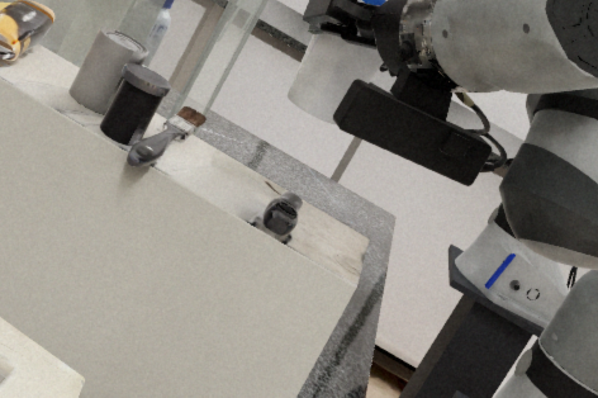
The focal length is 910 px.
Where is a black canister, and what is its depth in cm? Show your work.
Location: (142, 105)
Edges: (115, 141), (142, 90)
Size in pixels = √((142 - 115)² + (141 - 90)²) = 58 px
Real size ≈ 4.4 cm
Distance = focal length · real size / size in pixels = 910 · 4.4 / 58 = 69.0 cm
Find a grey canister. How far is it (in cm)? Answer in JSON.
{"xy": [91, 94], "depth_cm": 70.1}
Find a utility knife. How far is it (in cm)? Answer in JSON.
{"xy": [22, 18], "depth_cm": 75.5}
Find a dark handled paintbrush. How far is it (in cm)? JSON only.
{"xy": [171, 128], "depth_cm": 74.4}
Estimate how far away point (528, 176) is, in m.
0.59
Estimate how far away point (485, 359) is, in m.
1.59
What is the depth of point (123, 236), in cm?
67.5
